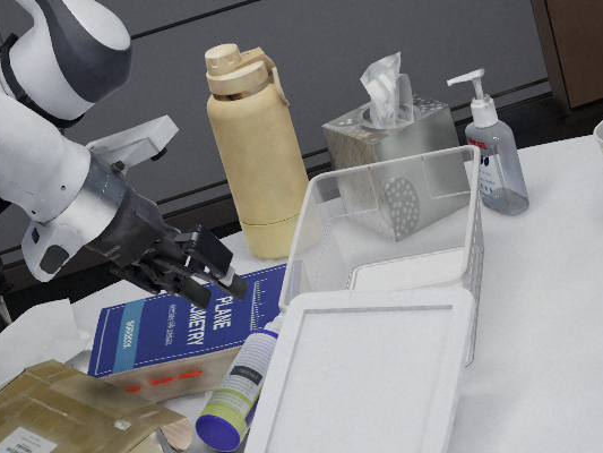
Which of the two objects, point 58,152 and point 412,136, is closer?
point 58,152

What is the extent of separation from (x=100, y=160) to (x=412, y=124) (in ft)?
1.782

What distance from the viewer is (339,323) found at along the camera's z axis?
243.4 centimetres

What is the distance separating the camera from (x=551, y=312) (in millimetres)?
2572

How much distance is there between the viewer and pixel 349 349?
7.892 ft

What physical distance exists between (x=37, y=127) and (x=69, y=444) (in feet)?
1.154

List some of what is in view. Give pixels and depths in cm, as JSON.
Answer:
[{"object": "hand sanitizer bottle", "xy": [510, 188], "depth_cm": 278.2}, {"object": "yellow bottle", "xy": [256, 139], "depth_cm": 279.8}, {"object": "tissue", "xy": [384, 86], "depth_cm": 277.9}]

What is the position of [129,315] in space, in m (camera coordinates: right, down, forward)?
(-0.194, 0.100, 2.736)

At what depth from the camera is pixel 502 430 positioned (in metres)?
2.378

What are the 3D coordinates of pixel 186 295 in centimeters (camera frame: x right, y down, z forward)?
(-11.8, 7.0, 247.7)

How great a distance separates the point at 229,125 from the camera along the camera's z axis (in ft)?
9.171

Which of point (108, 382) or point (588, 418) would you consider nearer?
point (588, 418)

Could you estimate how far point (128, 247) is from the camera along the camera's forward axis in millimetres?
2376

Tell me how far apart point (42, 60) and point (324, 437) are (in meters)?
0.453

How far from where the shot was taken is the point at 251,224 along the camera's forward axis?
9.366 ft

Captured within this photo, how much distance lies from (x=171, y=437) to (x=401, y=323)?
0.258 meters

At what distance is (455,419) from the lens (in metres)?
2.422
